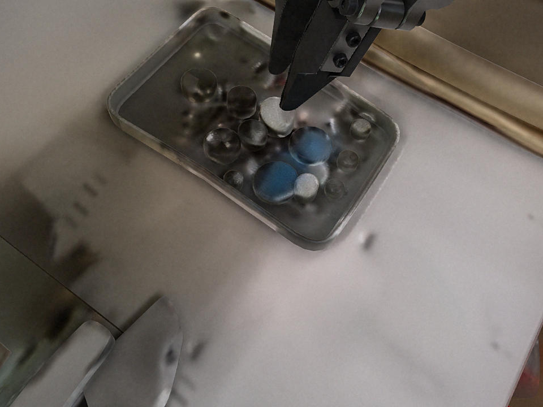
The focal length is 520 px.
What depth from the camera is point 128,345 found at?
0.19 meters

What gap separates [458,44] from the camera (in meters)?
0.26

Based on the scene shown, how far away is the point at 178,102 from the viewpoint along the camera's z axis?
25.4cm

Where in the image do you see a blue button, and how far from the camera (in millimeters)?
[271,174], 232 millimeters

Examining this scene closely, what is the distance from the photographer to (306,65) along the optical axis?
19.1cm

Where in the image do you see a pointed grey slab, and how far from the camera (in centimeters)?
[132,375], 18.6 centimeters

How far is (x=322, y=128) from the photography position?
253 millimetres

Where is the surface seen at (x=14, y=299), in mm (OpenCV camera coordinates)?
(-101, 38, 202)

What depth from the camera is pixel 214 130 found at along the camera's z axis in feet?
0.78

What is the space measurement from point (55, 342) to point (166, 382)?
46 mm

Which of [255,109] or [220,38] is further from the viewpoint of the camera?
[220,38]

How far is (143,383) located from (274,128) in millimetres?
123

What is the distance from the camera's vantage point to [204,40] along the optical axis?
0.28 metres

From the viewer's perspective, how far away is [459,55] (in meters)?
0.24

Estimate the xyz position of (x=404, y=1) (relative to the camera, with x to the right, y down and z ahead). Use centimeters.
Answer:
(4.3, -6.4, 16.5)

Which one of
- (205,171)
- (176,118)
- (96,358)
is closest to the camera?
(96,358)

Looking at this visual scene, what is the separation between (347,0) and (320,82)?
0.178 feet

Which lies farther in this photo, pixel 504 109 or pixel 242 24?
pixel 242 24

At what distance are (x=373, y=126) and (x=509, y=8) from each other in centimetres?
9.7
